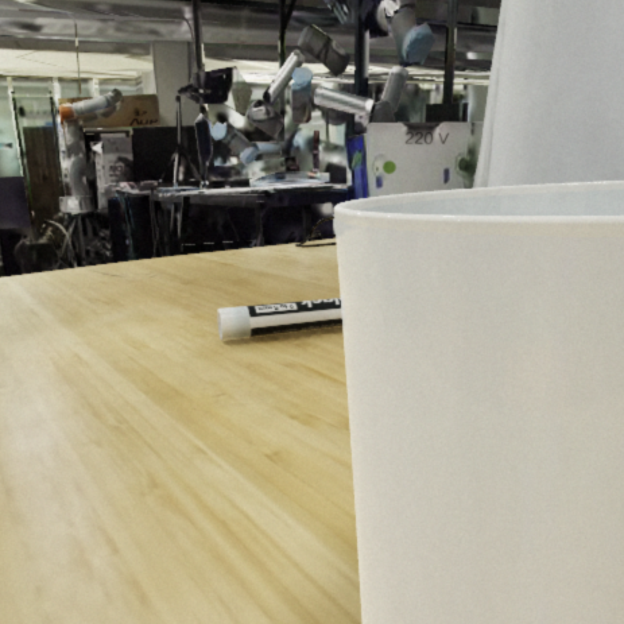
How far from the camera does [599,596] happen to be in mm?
51

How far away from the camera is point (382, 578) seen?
72 millimetres

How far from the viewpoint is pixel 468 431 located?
0.178 ft

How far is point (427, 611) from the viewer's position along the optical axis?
0.211 ft

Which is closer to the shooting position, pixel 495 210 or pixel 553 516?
pixel 553 516

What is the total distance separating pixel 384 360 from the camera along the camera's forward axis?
0.204 ft

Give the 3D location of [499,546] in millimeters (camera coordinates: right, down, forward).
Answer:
(18, 23, 55)

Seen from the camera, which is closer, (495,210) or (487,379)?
(487,379)

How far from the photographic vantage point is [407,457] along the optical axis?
6.2 cm

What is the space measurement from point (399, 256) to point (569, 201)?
0.07m

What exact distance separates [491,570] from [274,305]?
268 millimetres

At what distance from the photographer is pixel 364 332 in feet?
0.21

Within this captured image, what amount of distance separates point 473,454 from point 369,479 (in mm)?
20

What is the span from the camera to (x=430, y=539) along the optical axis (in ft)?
0.20

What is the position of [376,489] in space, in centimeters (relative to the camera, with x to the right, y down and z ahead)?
(0.8, 2.2, 6.9)

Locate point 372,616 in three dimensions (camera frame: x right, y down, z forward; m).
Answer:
(0.009, 0.043, 0.078)

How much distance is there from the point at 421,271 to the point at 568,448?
0.02 m

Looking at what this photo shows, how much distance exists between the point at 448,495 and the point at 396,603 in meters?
0.02

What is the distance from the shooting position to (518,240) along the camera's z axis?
4.7cm
